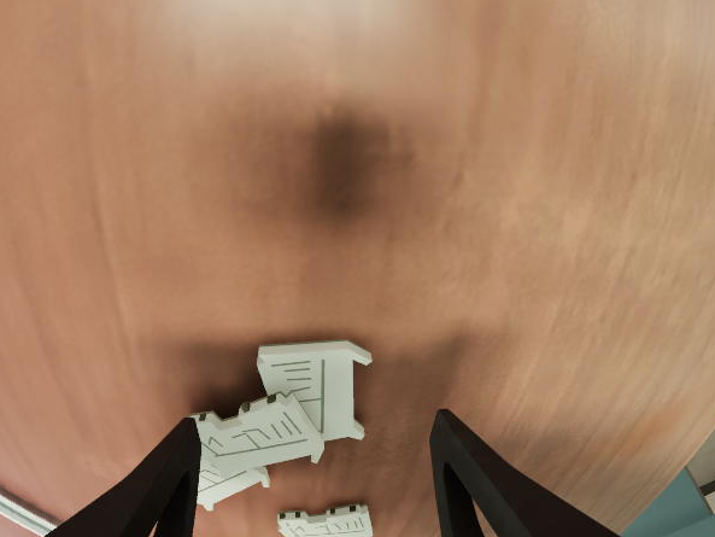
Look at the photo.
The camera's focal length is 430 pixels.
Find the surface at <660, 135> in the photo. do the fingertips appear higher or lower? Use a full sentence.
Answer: In the photo, the fingertips appear lower than the surface at <660, 135>.
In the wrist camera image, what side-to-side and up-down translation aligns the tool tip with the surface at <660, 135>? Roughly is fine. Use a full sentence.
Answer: The horizontal and vertical correction to target the surface at <660, 135> is 11 centimeters right and 9 centimeters up.
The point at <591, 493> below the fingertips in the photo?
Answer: Yes.
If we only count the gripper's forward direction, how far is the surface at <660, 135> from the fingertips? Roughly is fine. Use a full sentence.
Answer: The approach-axis offset between the TCP and the surface at <660, 135> is 3 centimeters.
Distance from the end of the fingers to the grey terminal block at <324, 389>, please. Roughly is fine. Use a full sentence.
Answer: The straight-line distance between the gripper tips and the grey terminal block at <324, 389> is 3 centimeters.
